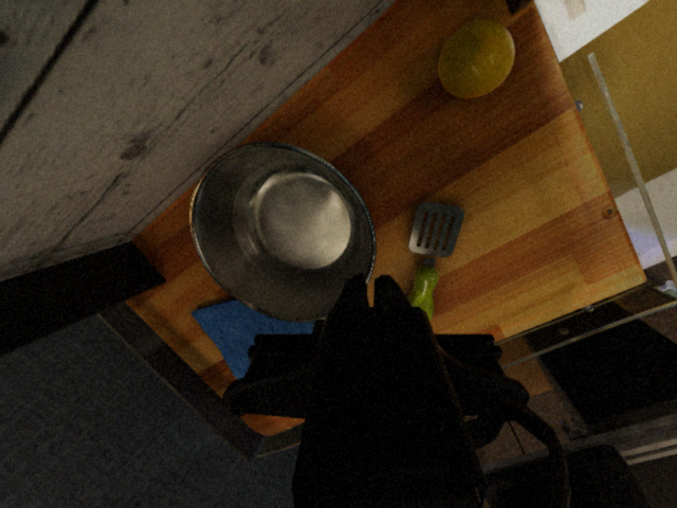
The yellow fruit @ <479, 40> has a depth from the camera of 4.6 in.
The silver metal bowl @ <254, 232> has a depth from the camera of 8.6 in.
The spatula @ <456, 212> has a depth from the camera of 6.8 in.
The spot at pixel <496, 119> has a depth from the camera of 6.1 in.
The spot at pixel <164, 291> has a depth from the camera of 10.4 in.
The spot at pixel <474, 417> has a depth from the camera of 26.7 in.
The camera sees the spot at pixel <507, 159> at a depth of 6.4 in.
